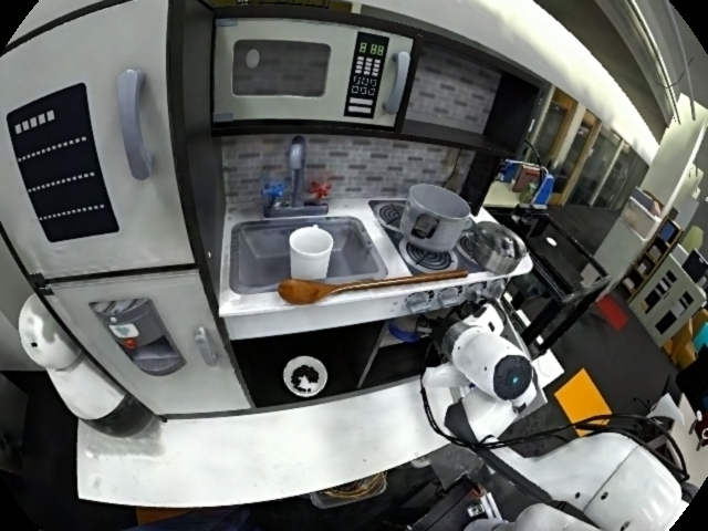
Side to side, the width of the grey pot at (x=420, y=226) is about 4.6 inches.
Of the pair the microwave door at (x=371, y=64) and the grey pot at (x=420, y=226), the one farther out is the grey pot.
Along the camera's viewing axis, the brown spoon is 15.9 inches out.
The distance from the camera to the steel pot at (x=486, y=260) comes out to 19.7 inches.
